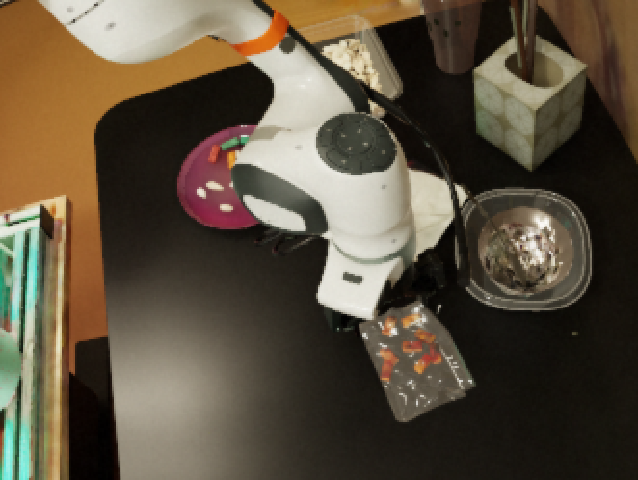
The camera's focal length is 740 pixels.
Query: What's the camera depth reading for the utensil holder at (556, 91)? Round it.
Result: 0.94 m
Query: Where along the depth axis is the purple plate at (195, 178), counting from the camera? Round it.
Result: 1.11 m
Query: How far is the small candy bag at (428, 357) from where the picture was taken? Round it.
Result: 0.88 m
